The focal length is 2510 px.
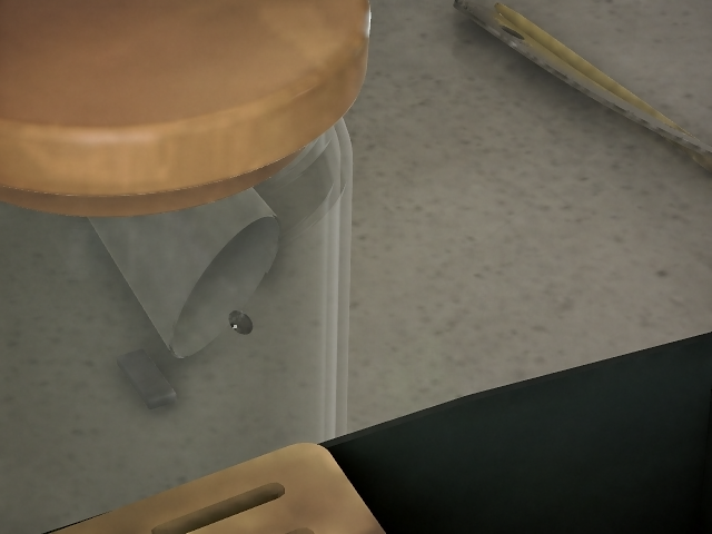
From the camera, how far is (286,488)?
470 millimetres

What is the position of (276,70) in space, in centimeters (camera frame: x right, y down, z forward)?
(-1.8, -4.5, 57.2)

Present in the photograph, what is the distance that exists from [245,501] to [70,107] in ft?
0.41

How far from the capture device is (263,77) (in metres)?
0.57

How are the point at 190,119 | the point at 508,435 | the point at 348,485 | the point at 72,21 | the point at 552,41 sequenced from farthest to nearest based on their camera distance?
the point at 552,41, the point at 72,21, the point at 190,119, the point at 508,435, the point at 348,485

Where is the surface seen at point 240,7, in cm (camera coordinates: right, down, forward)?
(-2.7, -6.2, 59.8)

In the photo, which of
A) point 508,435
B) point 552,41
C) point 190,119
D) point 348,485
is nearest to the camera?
point 348,485

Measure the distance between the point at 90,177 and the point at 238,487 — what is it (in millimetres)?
111

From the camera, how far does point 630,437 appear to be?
51.7cm

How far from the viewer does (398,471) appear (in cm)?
49.6

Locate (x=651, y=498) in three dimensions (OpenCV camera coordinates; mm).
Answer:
(62, 49, 529)

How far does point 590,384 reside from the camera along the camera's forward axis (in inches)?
19.89

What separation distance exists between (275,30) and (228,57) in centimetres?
1.7

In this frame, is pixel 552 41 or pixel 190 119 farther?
pixel 552 41

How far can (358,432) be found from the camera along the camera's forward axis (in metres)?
0.49

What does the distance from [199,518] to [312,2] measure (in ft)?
0.57

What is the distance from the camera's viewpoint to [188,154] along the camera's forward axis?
0.56 metres

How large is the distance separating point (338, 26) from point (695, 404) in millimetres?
133

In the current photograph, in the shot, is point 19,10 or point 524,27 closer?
point 19,10

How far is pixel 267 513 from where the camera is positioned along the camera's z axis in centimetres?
46.5

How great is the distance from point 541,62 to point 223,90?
1.341 ft

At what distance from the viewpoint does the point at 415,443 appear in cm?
49.4

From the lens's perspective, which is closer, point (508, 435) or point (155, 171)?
point (508, 435)
